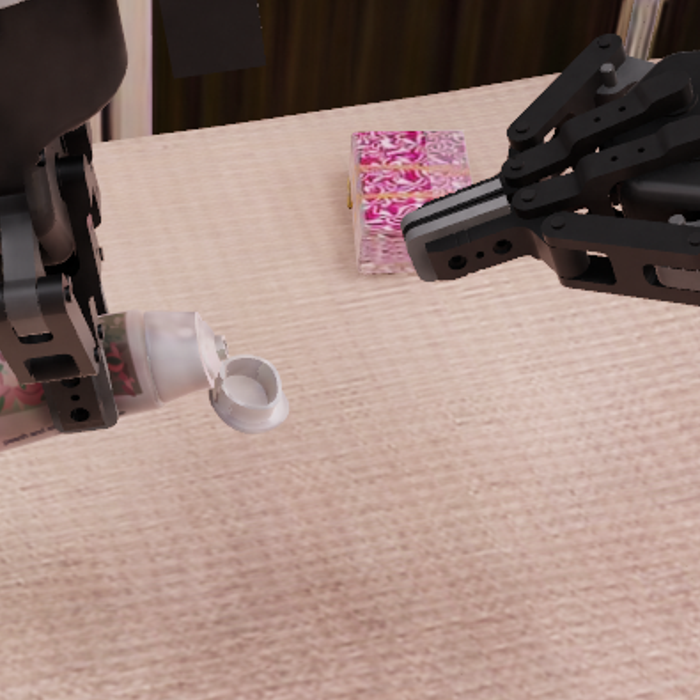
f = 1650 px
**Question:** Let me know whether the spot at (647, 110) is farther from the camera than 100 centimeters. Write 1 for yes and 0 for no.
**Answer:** 0

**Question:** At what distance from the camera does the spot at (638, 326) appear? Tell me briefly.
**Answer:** Relative to the camera, the spot at (638, 326) sits at a depth of 80.3 centimeters.

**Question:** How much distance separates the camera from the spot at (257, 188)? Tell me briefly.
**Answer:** In camera coordinates, the spot at (257, 188) has a depth of 86.5 centimeters.

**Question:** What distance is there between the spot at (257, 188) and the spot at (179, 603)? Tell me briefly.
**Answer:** The estimated distance from the spot at (179, 603) to the spot at (257, 188) is 28.6 centimeters.

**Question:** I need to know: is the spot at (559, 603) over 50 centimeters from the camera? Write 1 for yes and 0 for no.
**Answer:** 1

